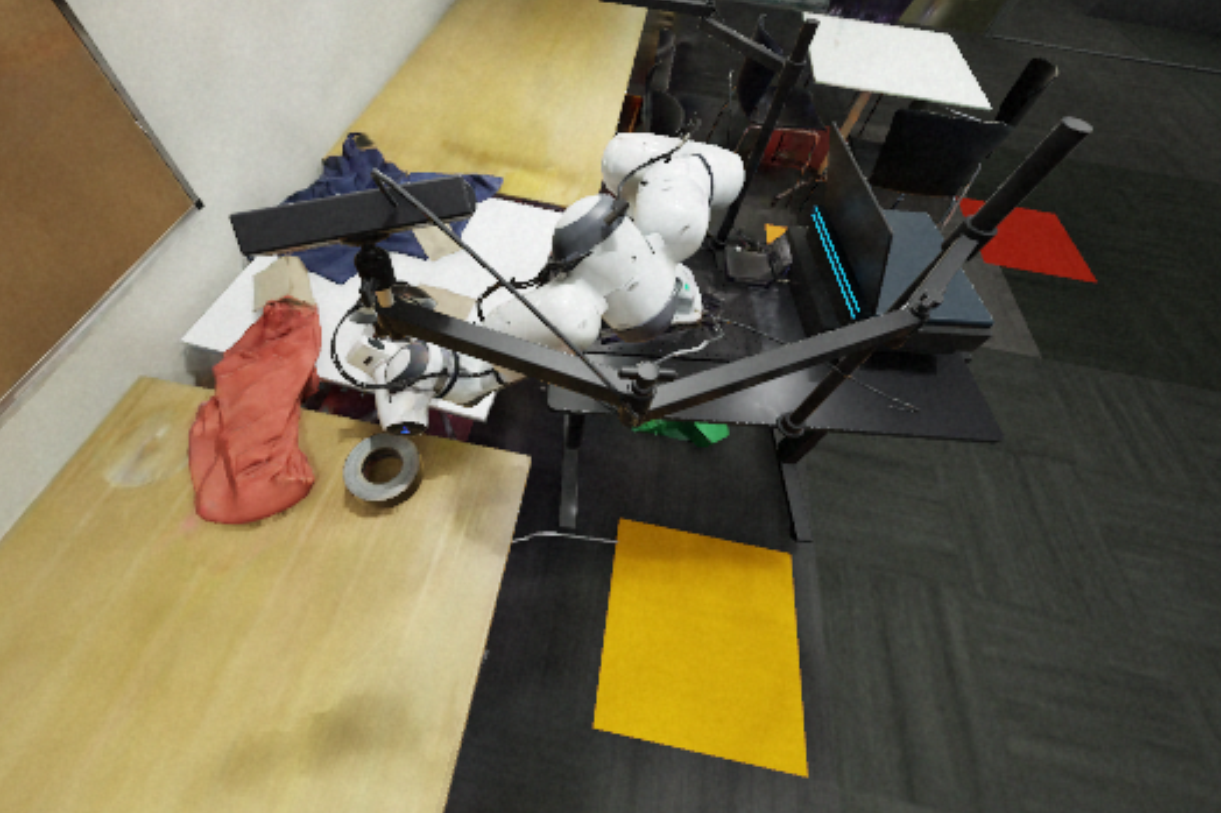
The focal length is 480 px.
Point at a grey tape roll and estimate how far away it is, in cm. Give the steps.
Position in the image: (383, 499)
Endpoints: (359, 443), (412, 497)
Apparent size = √((412 - 359)² + (497 - 443)²) = 76 px
True size ≈ 15.6 cm
Distance from the camera = focal length · true size / apparent size = 480 · 15.6 / 76 = 98.5 cm
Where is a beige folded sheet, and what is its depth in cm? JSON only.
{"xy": [287, 273], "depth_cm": 124.0}
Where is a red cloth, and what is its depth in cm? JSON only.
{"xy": [241, 425], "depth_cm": 96.9}
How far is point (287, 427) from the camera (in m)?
0.982
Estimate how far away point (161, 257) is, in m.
1.094
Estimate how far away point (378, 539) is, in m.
0.930
